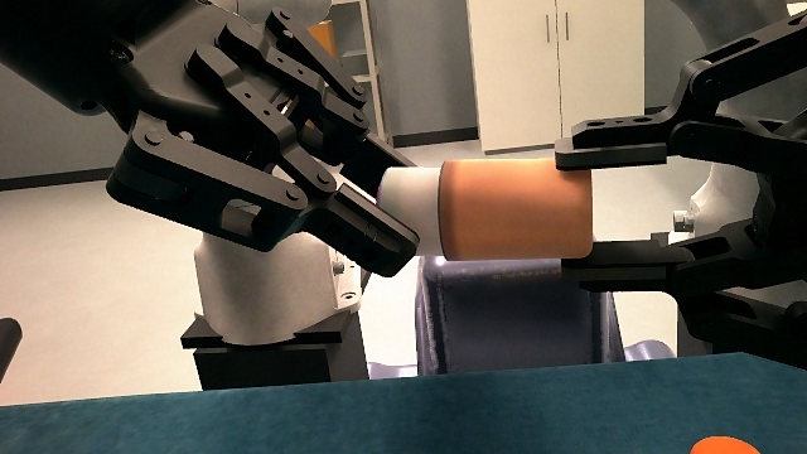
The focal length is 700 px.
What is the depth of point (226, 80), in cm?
24.2
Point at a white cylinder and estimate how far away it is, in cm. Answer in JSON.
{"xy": [409, 201], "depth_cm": 26.5}
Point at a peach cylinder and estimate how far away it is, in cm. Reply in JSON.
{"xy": [478, 225], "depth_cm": 25.7}
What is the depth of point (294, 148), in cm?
25.1
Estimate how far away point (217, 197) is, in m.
0.223
